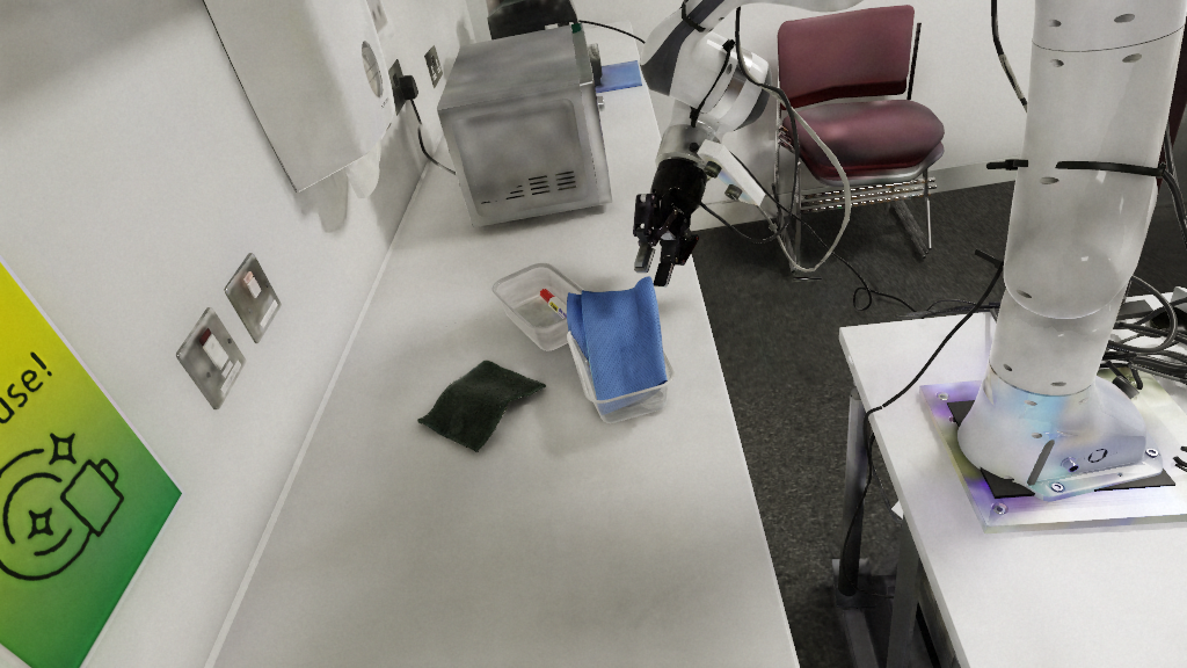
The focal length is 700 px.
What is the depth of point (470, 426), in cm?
90.8
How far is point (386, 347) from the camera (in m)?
1.11
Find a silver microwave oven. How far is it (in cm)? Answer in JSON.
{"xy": [554, 142], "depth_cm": 126.6}
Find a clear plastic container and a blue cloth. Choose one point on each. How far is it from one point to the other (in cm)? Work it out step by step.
Clear plastic container: at (649, 400), depth ≈ 86.7 cm
Blue cloth: at (613, 348), depth ≈ 95.0 cm
Difference across the image ≈ 7.6 cm
Depth difference = 95.0 − 86.7 = 8.3 cm
Distance = √(difference across the image² + depth difference²) = √(7.6² + 8.3²) = 11.3 cm
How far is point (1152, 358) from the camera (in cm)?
96.3
